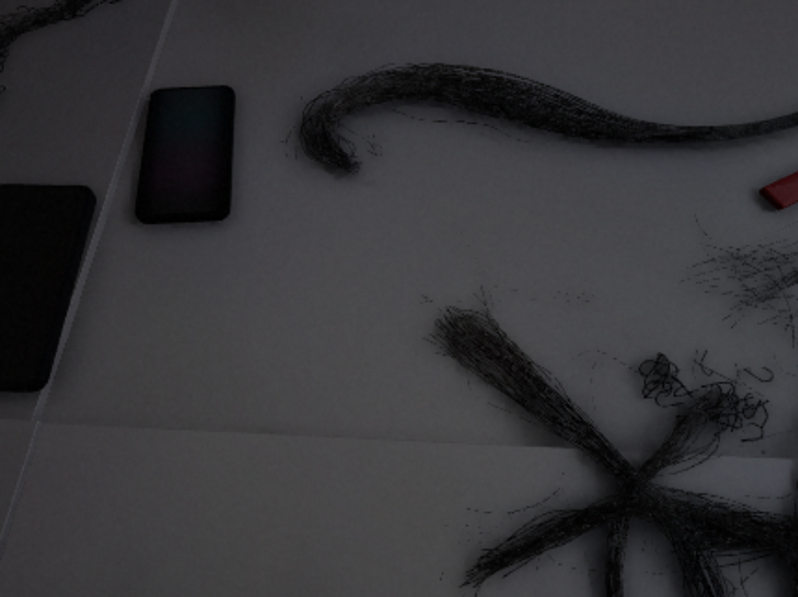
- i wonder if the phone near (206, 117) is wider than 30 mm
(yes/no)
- Yes
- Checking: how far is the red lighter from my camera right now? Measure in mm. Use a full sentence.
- The distance between the lens and the red lighter is 368 mm.
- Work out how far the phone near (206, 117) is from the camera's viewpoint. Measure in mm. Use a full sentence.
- The range from the camera to the phone near (206, 117) is 406 mm.
